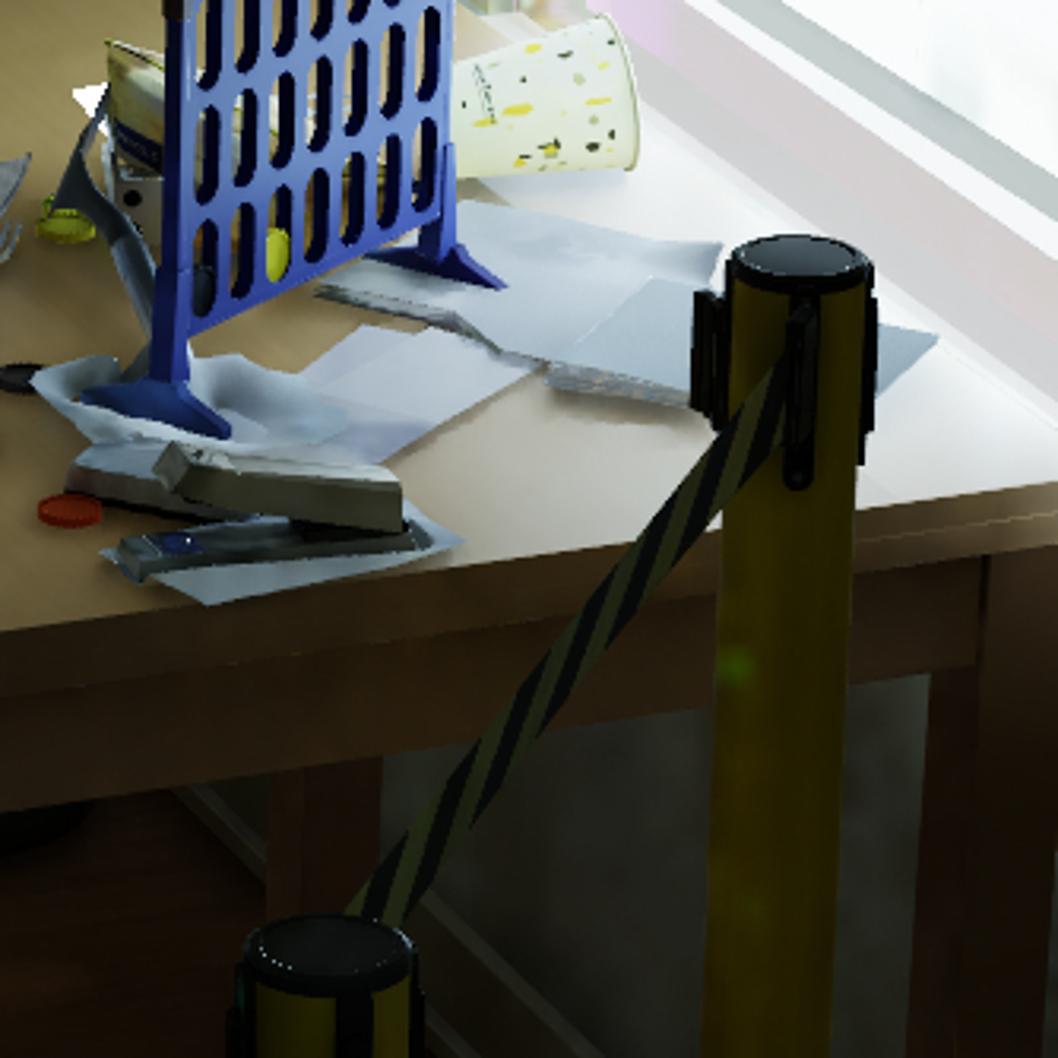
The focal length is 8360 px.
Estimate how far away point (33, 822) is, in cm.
563.7
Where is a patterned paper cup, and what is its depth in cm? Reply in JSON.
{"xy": [543, 128], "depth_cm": 468.7}
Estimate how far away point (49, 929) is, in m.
5.533
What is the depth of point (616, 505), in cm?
427.0
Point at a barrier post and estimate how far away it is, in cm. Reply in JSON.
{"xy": [362, 955], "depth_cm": 310.5}
